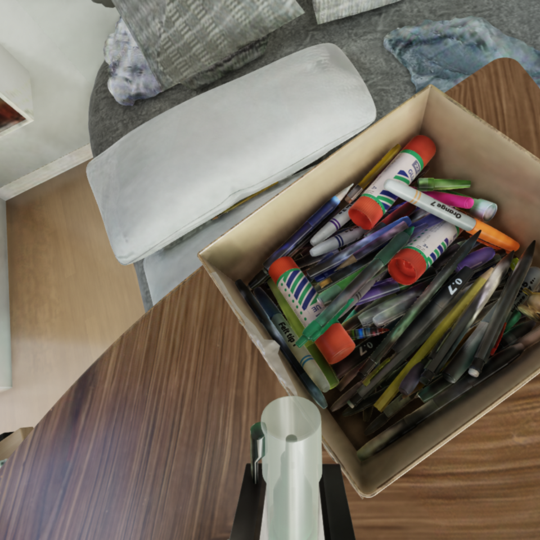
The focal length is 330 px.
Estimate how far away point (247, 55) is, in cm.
114.5
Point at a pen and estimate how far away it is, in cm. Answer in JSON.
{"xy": [327, 322], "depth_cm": 24.7}
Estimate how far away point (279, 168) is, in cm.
75.1
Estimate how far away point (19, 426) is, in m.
1.413
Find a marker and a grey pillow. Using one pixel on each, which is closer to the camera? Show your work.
Marker: at (406, 192), depth ≈ 26.9 cm
Grey pillow: at (160, 159), depth ≈ 72.5 cm
Comparison: 26.9 < 72.5
Answer: marker
